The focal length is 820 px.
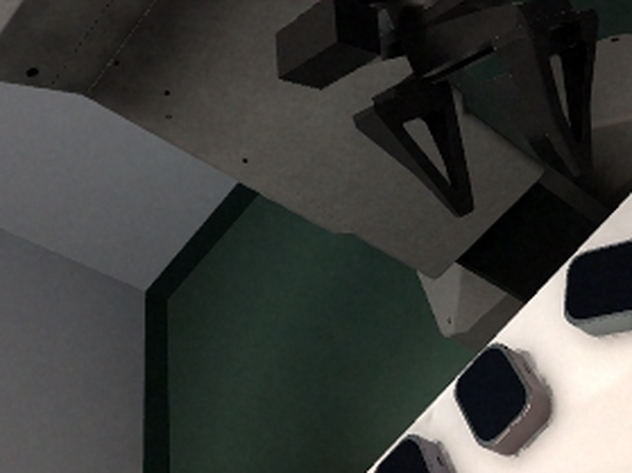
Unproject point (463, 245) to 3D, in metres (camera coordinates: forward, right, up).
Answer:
(0.814, 0.147, -0.009)

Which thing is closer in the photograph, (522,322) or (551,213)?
(522,322)

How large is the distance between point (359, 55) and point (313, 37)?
0.020 meters

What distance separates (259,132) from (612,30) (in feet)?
4.108

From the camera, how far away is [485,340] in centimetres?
115.2

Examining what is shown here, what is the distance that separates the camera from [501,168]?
30.03 inches

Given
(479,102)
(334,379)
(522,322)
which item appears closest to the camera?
(522,322)

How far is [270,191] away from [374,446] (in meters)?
1.117

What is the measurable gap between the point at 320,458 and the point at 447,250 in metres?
1.163

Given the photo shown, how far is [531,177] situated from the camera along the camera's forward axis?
0.775 meters

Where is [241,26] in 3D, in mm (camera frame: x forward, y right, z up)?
(640, -58, 164)

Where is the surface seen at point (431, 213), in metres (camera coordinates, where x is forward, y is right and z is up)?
(0.783, 0.111, 0.022)

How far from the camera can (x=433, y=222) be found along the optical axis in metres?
0.790

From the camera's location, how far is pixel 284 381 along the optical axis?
212.4 centimetres

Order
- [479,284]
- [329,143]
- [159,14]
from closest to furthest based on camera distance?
[159,14], [329,143], [479,284]

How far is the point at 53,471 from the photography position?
2161mm

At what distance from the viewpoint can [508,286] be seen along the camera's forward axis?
2.896 ft

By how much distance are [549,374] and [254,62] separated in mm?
342

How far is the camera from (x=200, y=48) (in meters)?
0.647

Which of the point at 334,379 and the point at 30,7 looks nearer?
the point at 30,7

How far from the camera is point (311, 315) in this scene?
2157 millimetres

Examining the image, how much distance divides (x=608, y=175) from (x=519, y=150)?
31.3cm

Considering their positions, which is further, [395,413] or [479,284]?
[395,413]
